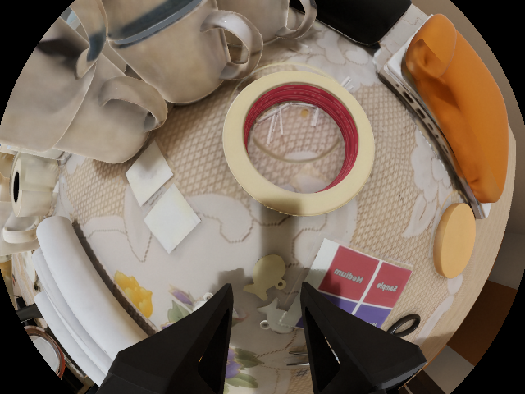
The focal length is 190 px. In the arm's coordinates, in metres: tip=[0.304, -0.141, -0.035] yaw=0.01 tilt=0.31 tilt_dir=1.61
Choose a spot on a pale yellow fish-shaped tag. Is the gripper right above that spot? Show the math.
Pale yellow fish-shaped tag: at (271, 270)
Going straight down, the gripper lands at: (266, 269)
Gap right in the picture ≈ 0.003 m
Gap up in the picture ≈ -0.001 m
Picture right, in the arm's axes = (cos(yaw), sin(yaw)) = (cos(0.01), sin(0.01)) = (1.000, 0.010)
Picture up, in the arm's axes = (-sin(yaw), cos(yaw)) = (-0.010, 1.000)
Move = gap right * picture right + gap up * picture up = 0.003 * (1.000, 0.010) + (-0.001) * (-0.010, 1.000) = (0.003, -0.001) m
New position = tip + move = (0.304, -0.141) + (0.003, -0.001) = (0.307, -0.142) m
Length of the move = sqrt(0.003^2 + (-0.001)^2) = 0.003 m
Lined up (within 0.02 m)? 0.003 < 0.02, so yes
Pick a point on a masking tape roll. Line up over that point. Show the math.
Masking tape roll: at (262, 92)
Going straight down, the gripper lands at: (266, 269)
Gap right in the picture ≈ -0.001 m
Gap up in the picture ≈ 0.129 m
Picture right, in the arm's axes = (cos(yaw), sin(yaw)) = (cos(0.01), sin(0.01)) = (1.000, 0.010)
Picture up, in the arm's axes = (-sin(yaw), cos(yaw)) = (-0.010, 1.000)
Move = gap right * picture right + gap up * picture up = -0.001 * (1.000, 0.010) + 0.129 * (-0.010, 1.000) = (-0.002, 0.129) m
New position = tip + move = (0.304, -0.141) + (-0.002, 0.129) = (0.302, -0.012) m
Length of the move = sqrt((-0.002)^2 + 0.129^2) = 0.129 m
Lined up already (within 0.02 m)? 0.129 >= 0.02, so no
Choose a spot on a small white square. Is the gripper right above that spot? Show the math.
Small white square: at (167, 226)
Going straight down, the gripper lands at: (266, 269)
Gap right in the picture ≈ -0.081 m
Gap up in the picture ≈ 0.033 m
Picture right, in the arm's axes = (cos(yaw), sin(yaw)) = (cos(0.01), sin(0.01)) = (1.000, 0.010)
Picture up, in the arm's axes = (-sin(yaw), cos(yaw)) = (-0.010, 1.000)
Move = gap right * picture right + gap up * picture up = -0.081 * (1.000, 0.010) + 0.033 * (-0.010, 1.000) = (-0.081, 0.032) m
New position = tip + move = (0.304, -0.141) + (-0.081, 0.032) = (0.223, -0.109) m
Length of the move = sqrt((-0.081)^2 + 0.032^2) = 0.087 m
Lined up (within 0.02 m)? 0.087 >= 0.02, so no
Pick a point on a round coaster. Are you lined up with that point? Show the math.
Round coaster: at (451, 227)
Going straight down, the gripper lands at: (266, 269)
Gap right in the picture ≈ 0.195 m
Gap up in the picture ≈ 0.020 m
Picture right, in the arm's axes = (cos(yaw), sin(yaw)) = (cos(0.01), sin(0.01)) = (1.000, 0.010)
Picture up, in the arm's axes = (-sin(yaw), cos(yaw)) = (-0.010, 1.000)
Move = gap right * picture right + gap up * picture up = 0.195 * (1.000, 0.010) + 0.020 * (-0.010, 1.000) = (0.195, 0.022) m
New position = tip + move = (0.304, -0.141) + (0.195, 0.022) = (0.499, -0.119) m
Length of the move = sqrt(0.195^2 + 0.022^2) = 0.196 m
Lined up (within 0.02 m)? 0.196 >= 0.02, so no
